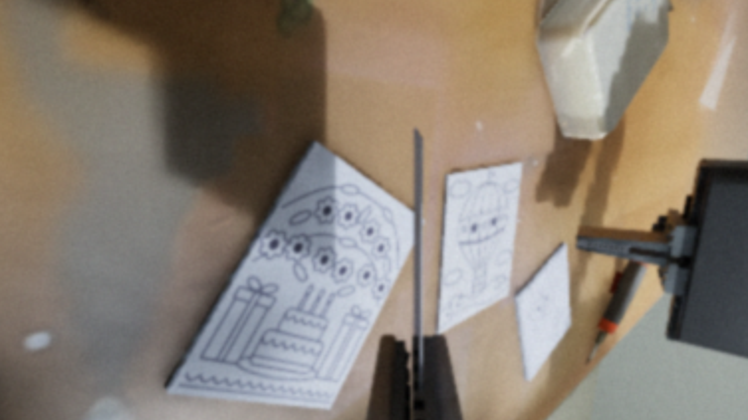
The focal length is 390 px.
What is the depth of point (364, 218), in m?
0.213
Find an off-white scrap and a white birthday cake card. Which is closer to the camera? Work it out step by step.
Off-white scrap: at (713, 96), depth ≈ 76.5 cm
White birthday cake card: at (290, 292), depth ≈ 19.1 cm
Compare the depths: 19.1 < 76.5
Closer to the camera: white birthday cake card
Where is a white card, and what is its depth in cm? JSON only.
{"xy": [544, 296], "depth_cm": 39.6}
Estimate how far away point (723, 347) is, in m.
0.293
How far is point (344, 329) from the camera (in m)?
0.219
